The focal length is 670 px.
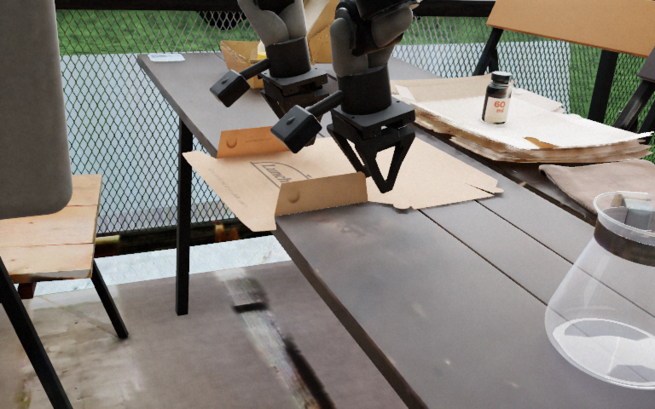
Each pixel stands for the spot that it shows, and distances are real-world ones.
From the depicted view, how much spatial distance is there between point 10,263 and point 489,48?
1.23m

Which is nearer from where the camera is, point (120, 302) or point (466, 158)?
point (466, 158)

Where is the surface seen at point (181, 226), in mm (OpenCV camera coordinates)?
(-357, 53, 1645)

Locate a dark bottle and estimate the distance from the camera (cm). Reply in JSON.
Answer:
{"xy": [495, 102], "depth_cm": 107.0}

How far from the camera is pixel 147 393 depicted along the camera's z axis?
1461 mm

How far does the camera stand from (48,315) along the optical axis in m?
1.71

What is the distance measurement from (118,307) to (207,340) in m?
0.28

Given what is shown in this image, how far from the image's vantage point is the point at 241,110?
3.725ft

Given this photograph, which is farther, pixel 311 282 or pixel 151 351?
pixel 151 351

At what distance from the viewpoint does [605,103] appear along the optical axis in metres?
2.27

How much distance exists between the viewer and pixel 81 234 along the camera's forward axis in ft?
3.92

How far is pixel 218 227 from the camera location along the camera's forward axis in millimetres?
1861

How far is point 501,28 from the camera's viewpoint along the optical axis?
1697 millimetres

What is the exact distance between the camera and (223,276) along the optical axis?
1940 mm

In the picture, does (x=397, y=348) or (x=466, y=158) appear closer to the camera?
(x=397, y=348)

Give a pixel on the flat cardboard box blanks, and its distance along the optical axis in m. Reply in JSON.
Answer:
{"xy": [461, 98], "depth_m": 1.212}

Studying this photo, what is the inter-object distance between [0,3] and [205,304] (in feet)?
4.52

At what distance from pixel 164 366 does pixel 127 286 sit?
1.266 feet

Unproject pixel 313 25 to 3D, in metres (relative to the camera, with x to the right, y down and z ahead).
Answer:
(-0.026, -0.327, 1.226)
